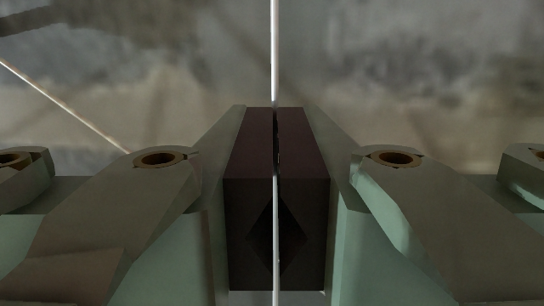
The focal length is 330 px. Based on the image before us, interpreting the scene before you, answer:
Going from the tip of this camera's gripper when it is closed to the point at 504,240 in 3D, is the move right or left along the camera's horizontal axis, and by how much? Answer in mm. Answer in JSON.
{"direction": "right", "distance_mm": 17}

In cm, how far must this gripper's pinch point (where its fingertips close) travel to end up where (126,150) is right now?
5.9

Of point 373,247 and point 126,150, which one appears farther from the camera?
point 126,150

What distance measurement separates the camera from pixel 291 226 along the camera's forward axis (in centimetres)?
6.2

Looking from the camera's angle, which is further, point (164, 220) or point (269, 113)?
point (269, 113)

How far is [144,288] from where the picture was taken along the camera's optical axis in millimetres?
41

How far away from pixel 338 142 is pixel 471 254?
3.8cm

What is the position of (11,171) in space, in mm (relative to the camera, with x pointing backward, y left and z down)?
(-37, 30, 2)

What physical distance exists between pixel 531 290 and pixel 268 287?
0.136 feet

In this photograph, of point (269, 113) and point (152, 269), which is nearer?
point (152, 269)

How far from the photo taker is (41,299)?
2.2 centimetres

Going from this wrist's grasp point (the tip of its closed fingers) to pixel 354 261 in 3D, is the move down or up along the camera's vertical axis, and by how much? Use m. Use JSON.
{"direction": "down", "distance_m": 0.016}

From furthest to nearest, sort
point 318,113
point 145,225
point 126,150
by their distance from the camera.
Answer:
point 126,150 > point 318,113 > point 145,225

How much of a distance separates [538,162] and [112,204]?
4.7 centimetres

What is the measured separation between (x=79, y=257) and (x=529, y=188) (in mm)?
46

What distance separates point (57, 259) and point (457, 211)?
0.03 m

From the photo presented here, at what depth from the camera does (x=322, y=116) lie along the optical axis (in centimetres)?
8.0

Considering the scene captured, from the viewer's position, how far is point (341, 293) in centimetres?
4.2

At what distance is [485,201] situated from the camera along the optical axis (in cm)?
3.0

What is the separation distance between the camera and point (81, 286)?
0.073 feet

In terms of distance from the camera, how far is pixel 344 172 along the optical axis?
4.8cm

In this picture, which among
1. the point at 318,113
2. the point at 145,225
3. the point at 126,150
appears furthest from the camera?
the point at 126,150

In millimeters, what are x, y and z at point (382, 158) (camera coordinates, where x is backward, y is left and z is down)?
(-42, -14, 1)

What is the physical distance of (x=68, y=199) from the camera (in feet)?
0.10

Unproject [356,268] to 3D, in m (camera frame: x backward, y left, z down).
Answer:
(-0.040, -0.010, 0.014)

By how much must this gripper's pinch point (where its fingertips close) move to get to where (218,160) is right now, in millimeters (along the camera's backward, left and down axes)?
(43, 10, 4)
